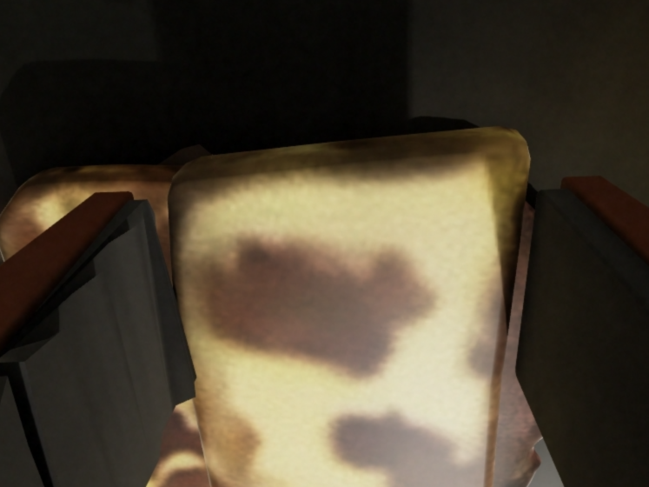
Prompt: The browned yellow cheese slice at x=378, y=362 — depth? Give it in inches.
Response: 2.8 inches.

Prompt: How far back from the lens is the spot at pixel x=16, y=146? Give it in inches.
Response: 4.2 inches.

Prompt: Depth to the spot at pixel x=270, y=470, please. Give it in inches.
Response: 3.2 inches.

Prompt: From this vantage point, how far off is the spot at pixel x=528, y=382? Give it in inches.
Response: 2.6 inches.

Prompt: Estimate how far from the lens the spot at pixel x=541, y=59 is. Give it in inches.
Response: 3.9 inches.

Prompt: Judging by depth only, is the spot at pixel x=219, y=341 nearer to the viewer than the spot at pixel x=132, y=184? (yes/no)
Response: Yes.

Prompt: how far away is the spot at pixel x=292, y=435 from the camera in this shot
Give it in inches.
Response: 3.0 inches.

